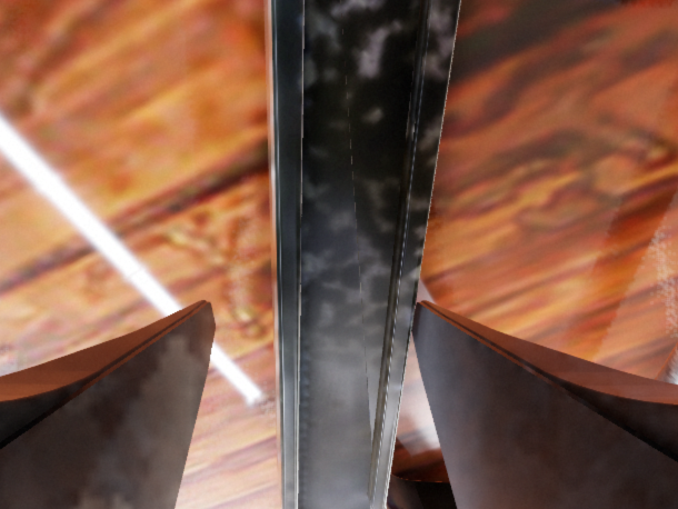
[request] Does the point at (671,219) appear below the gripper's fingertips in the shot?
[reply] No.
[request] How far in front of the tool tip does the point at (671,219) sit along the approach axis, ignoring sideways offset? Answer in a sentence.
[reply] Looking down the gripper's axis, the fingertips are behind the point at (671,219) by 0.020 m.
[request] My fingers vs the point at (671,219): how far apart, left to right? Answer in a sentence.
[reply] Lining my fingers up with the point at (671,219) takes a sideways move of 0.103 m to the right.
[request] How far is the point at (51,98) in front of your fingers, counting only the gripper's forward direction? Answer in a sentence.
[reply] Measured along the approach axis, the fingertips are short of the point at (51,98) by 0.025 m.
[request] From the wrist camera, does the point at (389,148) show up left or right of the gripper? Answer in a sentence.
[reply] To reach the point at (389,148), the hand has to go right.
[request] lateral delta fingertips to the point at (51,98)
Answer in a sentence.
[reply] The lateral offset of the point at (51,98) from the gripper fingertips is 0.064 m to the left.
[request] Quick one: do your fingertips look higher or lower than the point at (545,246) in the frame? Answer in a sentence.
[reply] In the frame, the fingertips appear lower than the point at (545,246).
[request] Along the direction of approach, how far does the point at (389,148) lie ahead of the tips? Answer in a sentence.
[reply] Counting only the direction the gripper points, the point at (389,148) is ahead of the jaw tips by 0.006 m.
